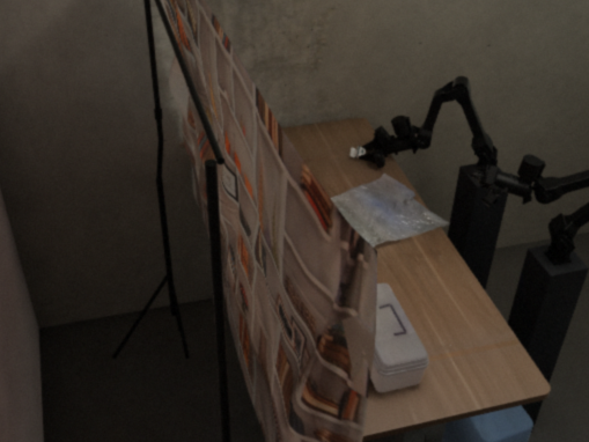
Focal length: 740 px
estimated 3D distance, the point at (485, 422) to the point at (457, 259) (feet) ... 1.9
depth to the point at (457, 259) (feet) ... 7.8
depth at the point at (400, 301) (feet) ... 7.3
Euclidean the point at (400, 301)–the point at (573, 278) (feet) ... 2.0
the point at (485, 422) depth estimate (feet) ... 8.1
the point at (10, 297) distance from viewpoint (feet) ... 8.7
depth to the point at (524, 178) (feet) ... 7.2
camera depth of the point at (525, 315) (feet) ... 8.3
